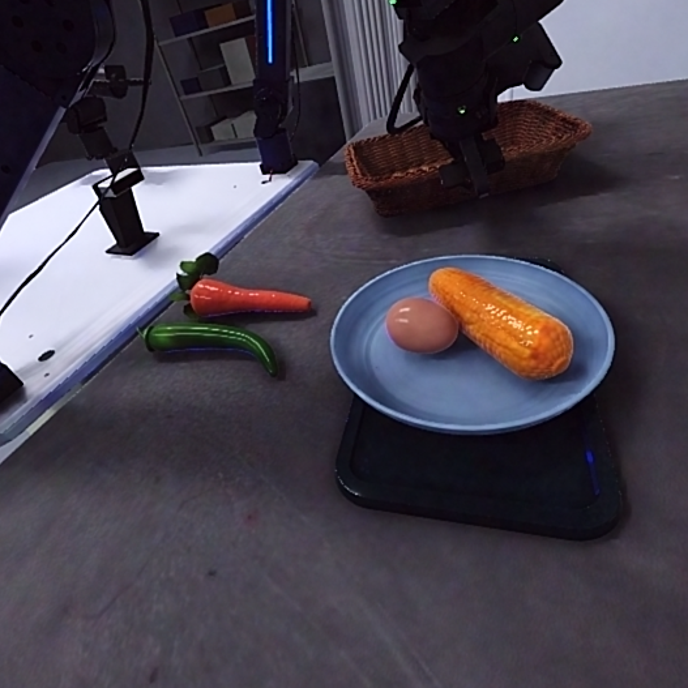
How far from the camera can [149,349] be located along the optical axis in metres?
0.417

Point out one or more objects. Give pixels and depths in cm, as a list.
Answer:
- red orange vegetable (229,298): 43.2 cm
- long green vegetable (214,334): 39.7 cm
- pinkish brown egg (422,320): 31.1 cm
- orange corn cob (508,334): 28.5 cm

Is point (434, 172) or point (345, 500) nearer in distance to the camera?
point (345, 500)

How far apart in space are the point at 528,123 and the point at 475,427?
1.819 ft

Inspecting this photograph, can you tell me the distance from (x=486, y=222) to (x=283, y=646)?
457 millimetres

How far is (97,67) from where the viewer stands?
29.6 cm

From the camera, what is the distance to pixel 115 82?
79.3cm

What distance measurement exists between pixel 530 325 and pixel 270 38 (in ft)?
2.081

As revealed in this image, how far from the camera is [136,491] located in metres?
0.305

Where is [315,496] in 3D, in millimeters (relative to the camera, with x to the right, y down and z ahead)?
(-19, 99, 277)

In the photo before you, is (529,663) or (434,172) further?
(434,172)

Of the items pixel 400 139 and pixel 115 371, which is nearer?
pixel 115 371

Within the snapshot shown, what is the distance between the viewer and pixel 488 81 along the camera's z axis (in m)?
0.363

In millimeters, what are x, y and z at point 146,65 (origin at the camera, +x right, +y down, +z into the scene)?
(-150, -211, 303)

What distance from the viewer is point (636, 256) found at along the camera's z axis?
401 millimetres

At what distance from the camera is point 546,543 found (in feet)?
0.765

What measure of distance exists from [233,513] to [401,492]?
0.366 feet

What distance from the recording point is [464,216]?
0.525 meters
